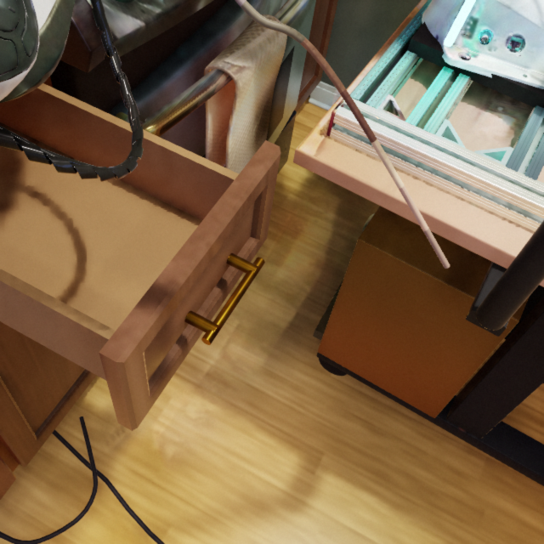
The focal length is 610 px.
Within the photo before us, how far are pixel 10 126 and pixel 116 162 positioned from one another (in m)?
0.163

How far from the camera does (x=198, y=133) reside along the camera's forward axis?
1.037 metres

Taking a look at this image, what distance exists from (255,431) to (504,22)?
0.936m

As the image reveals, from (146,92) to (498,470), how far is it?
1.081 meters

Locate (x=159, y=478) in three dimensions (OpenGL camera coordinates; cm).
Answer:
(-23.1, -42.3, -125.6)

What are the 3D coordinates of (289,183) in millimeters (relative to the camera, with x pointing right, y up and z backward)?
(50, 256, -1760)

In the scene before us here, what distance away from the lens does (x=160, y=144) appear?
2.145 feet

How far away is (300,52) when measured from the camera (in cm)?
139.3

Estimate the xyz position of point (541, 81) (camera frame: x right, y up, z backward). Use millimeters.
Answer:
(336, 237, -761)

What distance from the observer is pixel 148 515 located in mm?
1213

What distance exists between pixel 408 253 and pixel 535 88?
325 mm

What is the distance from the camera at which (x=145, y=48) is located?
84.1 cm

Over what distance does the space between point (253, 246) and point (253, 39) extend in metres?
0.387

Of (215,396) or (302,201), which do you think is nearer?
(215,396)

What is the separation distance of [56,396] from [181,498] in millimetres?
338

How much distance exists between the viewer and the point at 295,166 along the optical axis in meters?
1.801

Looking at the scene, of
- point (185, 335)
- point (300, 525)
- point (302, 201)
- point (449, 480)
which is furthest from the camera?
point (302, 201)

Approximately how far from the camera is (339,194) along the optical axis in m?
1.758

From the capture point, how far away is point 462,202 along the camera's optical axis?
709 mm

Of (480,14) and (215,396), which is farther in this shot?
(215,396)

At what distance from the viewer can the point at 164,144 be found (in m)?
0.655

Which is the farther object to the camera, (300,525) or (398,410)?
(398,410)

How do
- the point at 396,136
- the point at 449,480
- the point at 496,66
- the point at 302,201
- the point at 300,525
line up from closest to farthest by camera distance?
the point at 396,136
the point at 496,66
the point at 300,525
the point at 449,480
the point at 302,201
